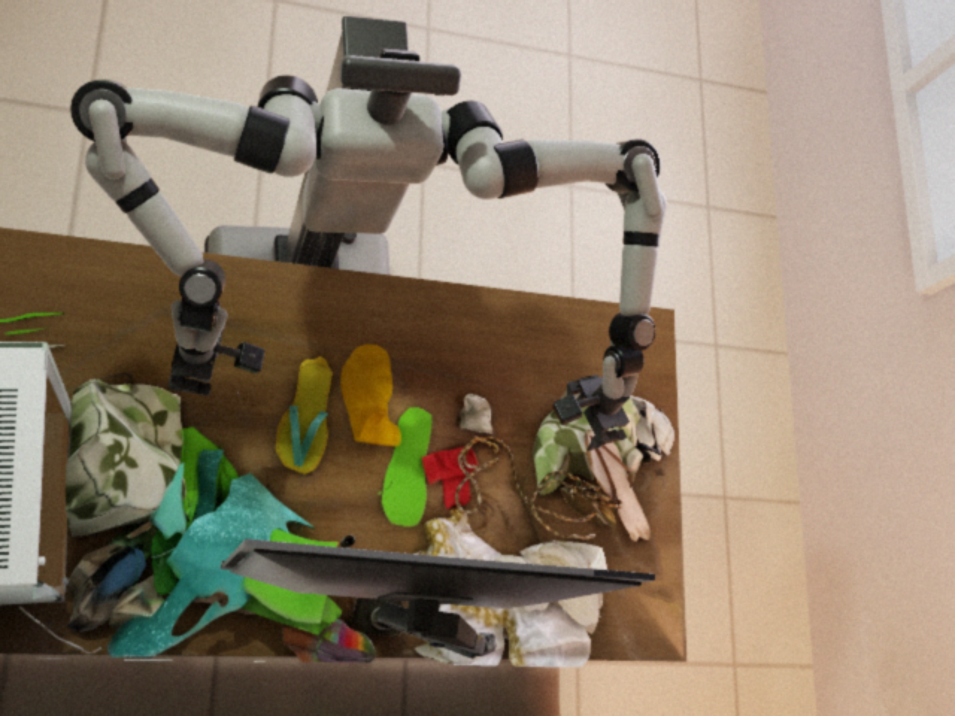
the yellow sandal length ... 0.22 m
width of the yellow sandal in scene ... 0.08 m
